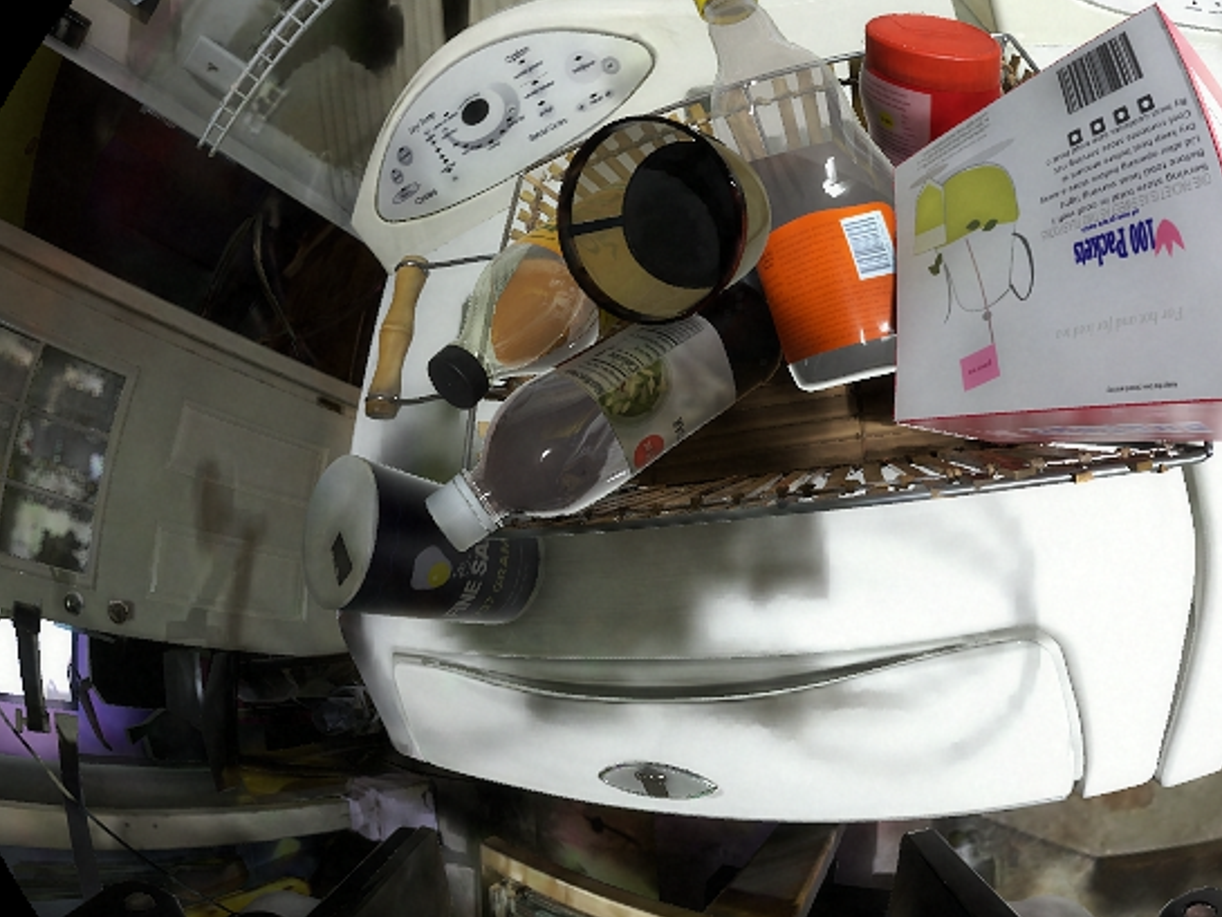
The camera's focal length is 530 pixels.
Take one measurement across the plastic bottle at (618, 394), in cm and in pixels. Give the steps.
Actual span ≈ 6.2 cm
Endpoints: (587, 347), (658, 455)
Apparent span = √((658 - 587)² + (455 - 347)²) = 129 px
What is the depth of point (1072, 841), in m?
0.73
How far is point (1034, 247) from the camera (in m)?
0.13
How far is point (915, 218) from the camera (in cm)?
18.7
